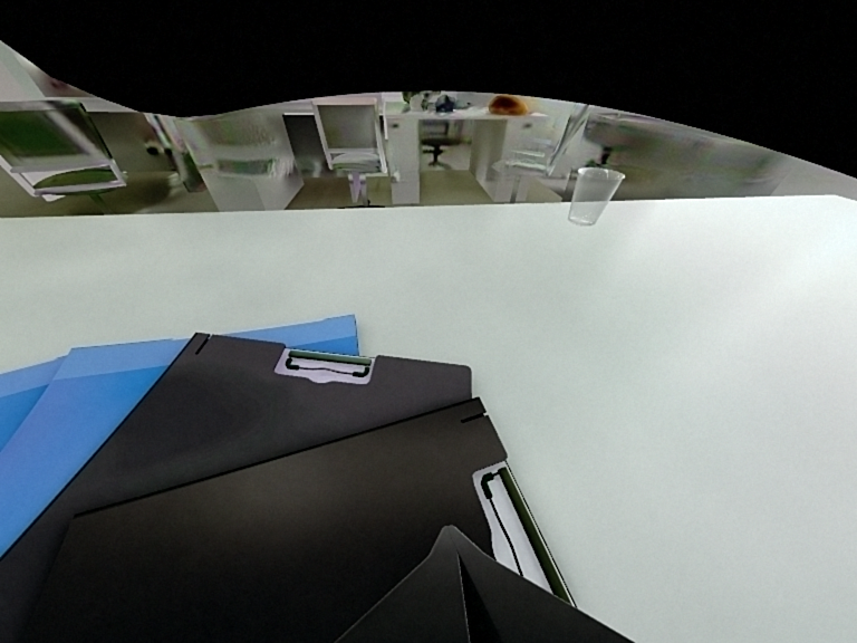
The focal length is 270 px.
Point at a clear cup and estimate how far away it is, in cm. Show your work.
Position in the image: (585, 195)
Endpoints: (589, 226), (602, 168)
Size in pixels = sqrt((602 - 589)^2 + (226 - 168)^2) = 59 px
Physical size ≈ 13.2 cm
Depth = focal length * physical size / size in pixels = 270 * 13.2 / 59 = 60.4 cm
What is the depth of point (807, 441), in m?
0.267
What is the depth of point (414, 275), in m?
0.474
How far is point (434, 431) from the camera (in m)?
0.242
